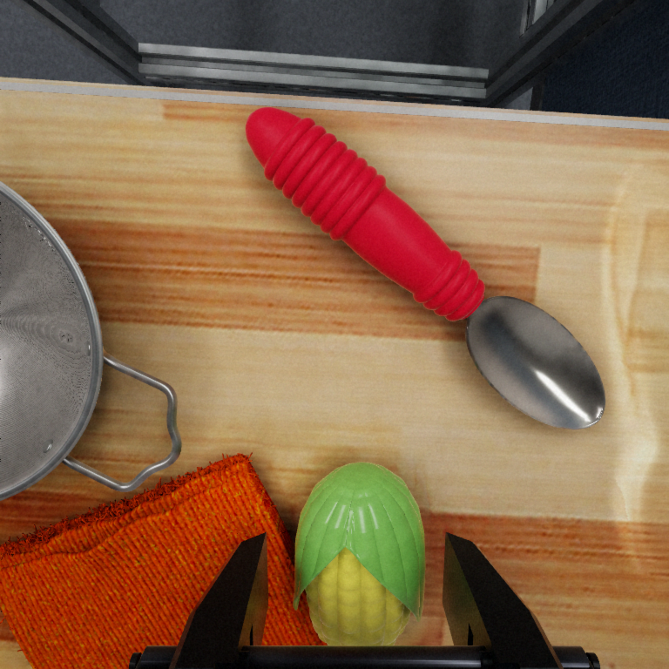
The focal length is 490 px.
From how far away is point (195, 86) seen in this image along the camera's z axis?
830 millimetres

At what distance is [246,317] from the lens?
163 millimetres

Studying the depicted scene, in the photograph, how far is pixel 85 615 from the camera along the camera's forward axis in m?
0.174

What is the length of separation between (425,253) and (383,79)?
649 mm

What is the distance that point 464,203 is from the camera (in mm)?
155

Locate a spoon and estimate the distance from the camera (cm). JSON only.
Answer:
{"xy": [522, 368], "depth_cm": 16.4}

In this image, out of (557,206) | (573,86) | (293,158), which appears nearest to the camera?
(293,158)

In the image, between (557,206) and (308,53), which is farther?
(308,53)

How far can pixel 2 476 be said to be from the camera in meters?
0.146

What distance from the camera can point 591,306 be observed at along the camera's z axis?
16.2 cm

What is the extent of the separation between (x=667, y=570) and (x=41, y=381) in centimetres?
23.1

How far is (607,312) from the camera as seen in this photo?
0.162 m

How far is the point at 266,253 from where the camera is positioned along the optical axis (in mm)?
158

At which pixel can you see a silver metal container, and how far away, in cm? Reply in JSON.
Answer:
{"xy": [50, 297], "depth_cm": 15.3}

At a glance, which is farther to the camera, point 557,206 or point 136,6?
point 136,6

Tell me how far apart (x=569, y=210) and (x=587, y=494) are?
0.100 meters

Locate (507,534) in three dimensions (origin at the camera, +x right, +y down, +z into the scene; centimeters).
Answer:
(6.3, 7.3, 18.0)

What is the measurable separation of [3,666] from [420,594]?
0.167m

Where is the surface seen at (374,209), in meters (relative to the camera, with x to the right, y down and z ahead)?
(0.011, -0.034, 0.135)
